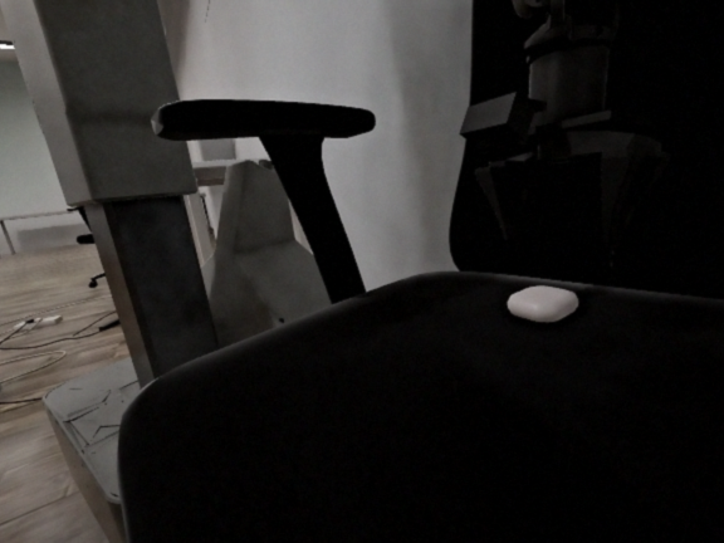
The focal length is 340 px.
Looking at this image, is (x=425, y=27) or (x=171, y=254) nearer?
(x=171, y=254)

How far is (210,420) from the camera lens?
0.235 metres

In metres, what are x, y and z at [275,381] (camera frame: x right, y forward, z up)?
(-0.068, 0.273, -0.087)

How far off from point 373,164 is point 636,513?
114.6 cm

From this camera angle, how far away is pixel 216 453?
8.06 inches

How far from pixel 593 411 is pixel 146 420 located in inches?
11.66

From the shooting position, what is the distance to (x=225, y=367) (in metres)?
0.307

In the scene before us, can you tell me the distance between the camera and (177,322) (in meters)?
0.621

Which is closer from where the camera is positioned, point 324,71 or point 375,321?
point 375,321

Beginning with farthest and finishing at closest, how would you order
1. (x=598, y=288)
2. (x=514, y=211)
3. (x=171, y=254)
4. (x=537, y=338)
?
(x=171, y=254) → (x=598, y=288) → (x=514, y=211) → (x=537, y=338)

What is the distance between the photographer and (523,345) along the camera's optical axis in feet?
0.921

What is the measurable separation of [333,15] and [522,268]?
46.09 inches

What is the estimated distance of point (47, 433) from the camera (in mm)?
1000

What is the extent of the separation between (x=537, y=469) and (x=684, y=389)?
0.403ft

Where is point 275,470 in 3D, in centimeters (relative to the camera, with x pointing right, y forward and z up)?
(-4.6, 18.5, -10.7)

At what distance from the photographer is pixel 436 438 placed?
7.59 inches

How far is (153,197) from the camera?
578 millimetres

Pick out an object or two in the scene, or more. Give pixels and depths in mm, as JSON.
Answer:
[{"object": "small white case", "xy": [553, 303], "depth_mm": 309}]
